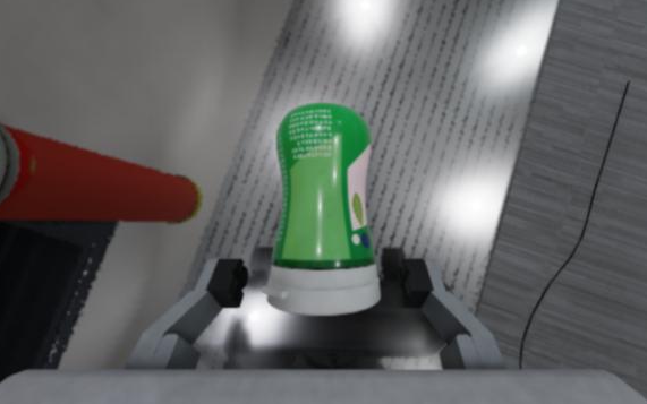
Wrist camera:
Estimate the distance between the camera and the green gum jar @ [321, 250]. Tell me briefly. Estimated at 95 millimetres.
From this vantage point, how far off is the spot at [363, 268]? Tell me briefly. Around 98 millimetres.
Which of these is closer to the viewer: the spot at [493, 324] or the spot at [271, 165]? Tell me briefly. Going with the spot at [271, 165].
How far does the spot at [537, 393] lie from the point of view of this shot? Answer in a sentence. I'd estimate 66 millimetres.
